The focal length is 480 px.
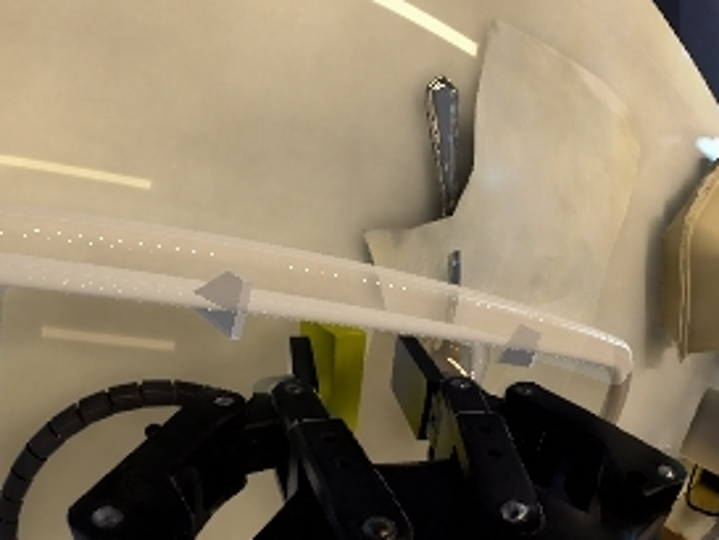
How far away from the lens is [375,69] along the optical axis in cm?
19.0

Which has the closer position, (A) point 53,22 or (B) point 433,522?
(B) point 433,522

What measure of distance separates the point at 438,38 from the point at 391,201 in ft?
0.267

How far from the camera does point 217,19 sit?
151 millimetres

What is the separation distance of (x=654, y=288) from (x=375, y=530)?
16.67 inches

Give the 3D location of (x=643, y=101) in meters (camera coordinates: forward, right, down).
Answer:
(0.321, 0.230, -0.133)

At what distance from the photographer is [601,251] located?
1.020ft

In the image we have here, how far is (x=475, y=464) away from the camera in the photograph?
88 mm

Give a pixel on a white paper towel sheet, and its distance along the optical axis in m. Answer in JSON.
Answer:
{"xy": [554, 109], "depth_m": 0.254}

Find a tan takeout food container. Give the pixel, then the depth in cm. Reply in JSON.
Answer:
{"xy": [715, 238], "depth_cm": 32.4}

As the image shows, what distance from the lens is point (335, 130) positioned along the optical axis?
0.186 metres

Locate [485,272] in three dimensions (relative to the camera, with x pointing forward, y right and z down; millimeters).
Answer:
(242, 65, 1)

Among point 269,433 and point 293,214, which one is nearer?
point 269,433

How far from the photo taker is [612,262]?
330 mm

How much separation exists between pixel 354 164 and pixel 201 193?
0.064 m

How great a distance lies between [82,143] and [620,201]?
1.072 ft

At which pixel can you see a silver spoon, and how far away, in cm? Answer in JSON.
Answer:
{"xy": [446, 148], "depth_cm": 21.2}

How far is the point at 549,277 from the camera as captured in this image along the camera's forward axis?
28.1 centimetres

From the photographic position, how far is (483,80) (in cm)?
22.0

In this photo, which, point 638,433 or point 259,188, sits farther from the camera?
point 638,433
